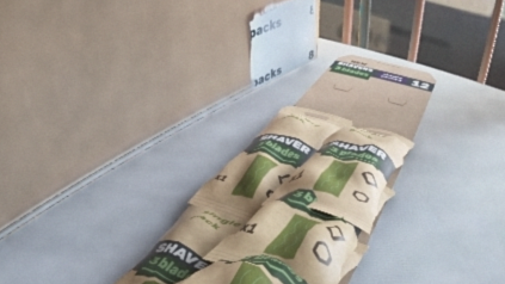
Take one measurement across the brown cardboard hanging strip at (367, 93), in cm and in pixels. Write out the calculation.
True size ≈ 11.4 cm
Edge pixels: (315, 81), (426, 108)
Size in pixels = √((426 - 315)² + (108 - 81)²) = 114 px
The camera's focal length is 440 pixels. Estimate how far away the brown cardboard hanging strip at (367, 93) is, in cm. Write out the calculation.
Distance from the camera = focal length × true size / size in pixels = 440 × 11.4 / 114 = 44.0 cm
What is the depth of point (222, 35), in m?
0.361
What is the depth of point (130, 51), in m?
0.301
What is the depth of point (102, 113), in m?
0.309
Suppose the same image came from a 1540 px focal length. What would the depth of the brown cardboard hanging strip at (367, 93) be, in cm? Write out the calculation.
Distance from the camera = focal length × true size / size in pixels = 1540 × 11.4 / 114 = 154.0 cm
